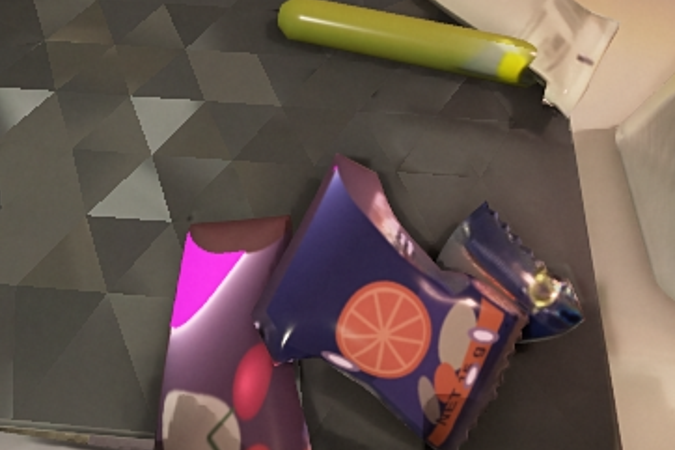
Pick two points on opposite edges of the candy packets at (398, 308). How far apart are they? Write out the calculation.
Real size ~ 6.9 cm
Edge pixels: (287, 248), (508, 368)
Size in the image = sqrt((508 - 287)**2 + (368 - 248)**2) = 251 px
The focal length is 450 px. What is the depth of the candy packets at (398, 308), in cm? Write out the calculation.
Distance from the camera = focal length * real size / size in the image = 450 * 6.9 / 251 = 12.4 cm
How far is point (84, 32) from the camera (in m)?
0.193
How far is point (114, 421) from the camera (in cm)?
12.8
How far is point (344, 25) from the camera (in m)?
0.179
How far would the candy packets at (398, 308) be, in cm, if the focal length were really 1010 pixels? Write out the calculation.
Distance from the camera = focal length * real size / size in the image = 1010 * 6.9 / 251 = 27.8 cm
